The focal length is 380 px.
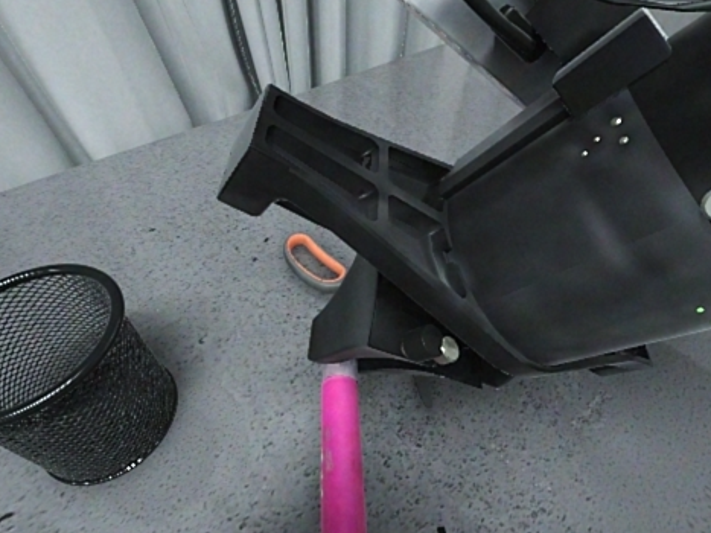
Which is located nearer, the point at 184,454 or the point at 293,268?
the point at 184,454

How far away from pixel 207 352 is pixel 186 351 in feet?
0.052

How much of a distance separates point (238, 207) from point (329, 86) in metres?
0.569

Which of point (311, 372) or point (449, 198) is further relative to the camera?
point (311, 372)

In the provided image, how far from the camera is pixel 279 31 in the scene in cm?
51.2

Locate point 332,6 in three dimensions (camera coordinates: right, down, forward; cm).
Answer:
(-3.8, -35.5, 53.2)

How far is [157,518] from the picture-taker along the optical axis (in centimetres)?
19.7

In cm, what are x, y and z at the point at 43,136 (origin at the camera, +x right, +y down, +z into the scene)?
(-34.6, -14.2, 39.5)

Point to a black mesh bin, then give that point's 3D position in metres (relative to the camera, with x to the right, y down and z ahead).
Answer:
(145, 398), at (-0.119, 0.073, 0.202)

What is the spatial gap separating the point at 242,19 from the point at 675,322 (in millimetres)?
558

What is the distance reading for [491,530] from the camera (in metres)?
0.204

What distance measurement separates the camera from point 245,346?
0.272m

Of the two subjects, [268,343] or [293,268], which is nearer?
[268,343]

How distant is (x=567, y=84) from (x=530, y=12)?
4.8cm

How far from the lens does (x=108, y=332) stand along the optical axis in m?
0.164

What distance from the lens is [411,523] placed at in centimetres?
20.4

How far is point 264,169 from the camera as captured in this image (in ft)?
0.234

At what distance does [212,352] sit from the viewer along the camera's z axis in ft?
0.877
